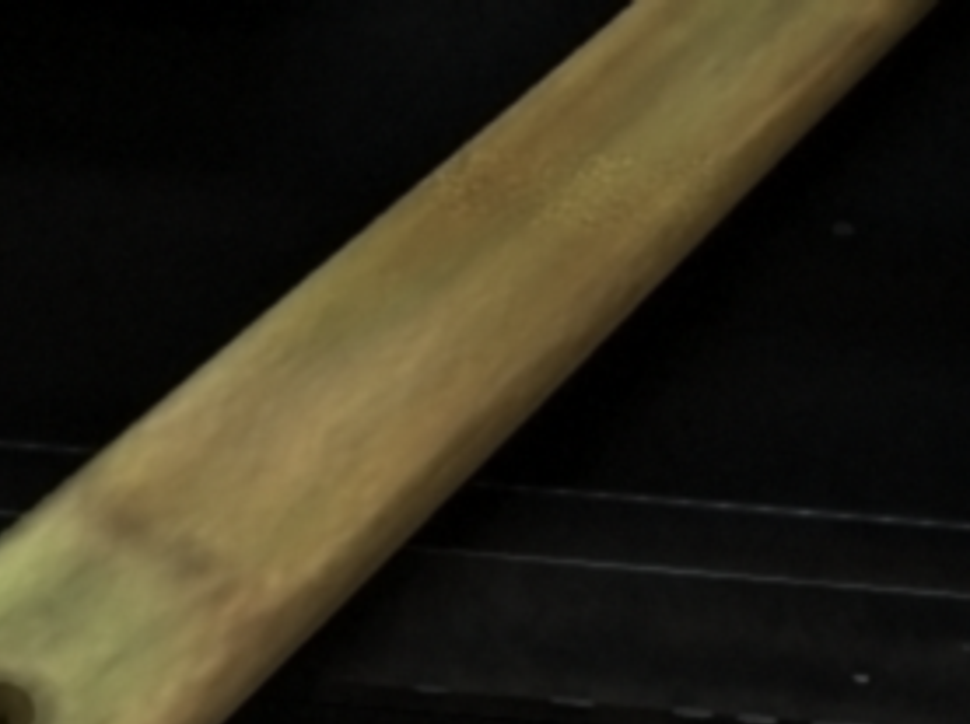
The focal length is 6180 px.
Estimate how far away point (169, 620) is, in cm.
52.3
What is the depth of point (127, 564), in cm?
52.6
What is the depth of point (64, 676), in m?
0.518
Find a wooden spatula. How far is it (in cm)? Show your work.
Position in the image: (334, 473)
Endpoints: (266, 314), (444, 500)
Size in pixels = √((444 - 266)² + (500 - 314)²) = 257 px
True size ≈ 2.4 cm
Depth = focal length × true size / size in pixels = 6180 × 2.4 / 257 = 57.7 cm
